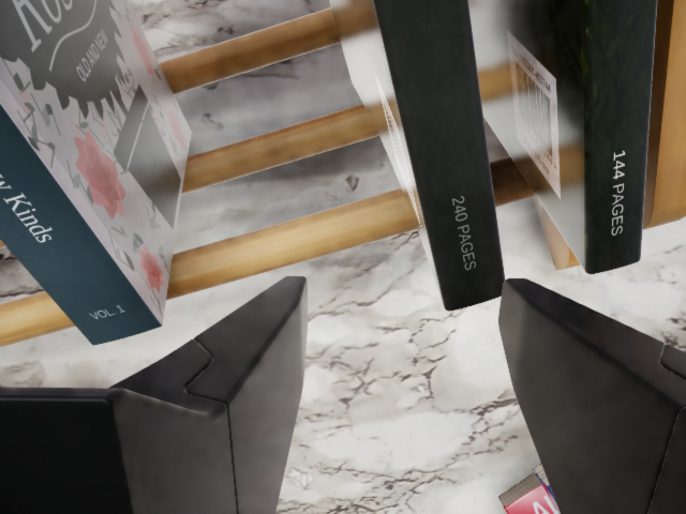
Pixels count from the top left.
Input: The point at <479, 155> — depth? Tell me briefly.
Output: Depth: 11.8 centimeters.
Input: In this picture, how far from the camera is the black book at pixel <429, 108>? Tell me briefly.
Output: 11.0 centimeters, roughly.
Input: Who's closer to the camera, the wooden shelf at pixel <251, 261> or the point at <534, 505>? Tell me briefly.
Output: The wooden shelf at pixel <251, 261> is the nearer one.
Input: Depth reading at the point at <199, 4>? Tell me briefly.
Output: 30.2 centimeters from the camera.
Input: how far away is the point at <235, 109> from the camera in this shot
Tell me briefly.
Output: It's about 29.6 centimeters away.
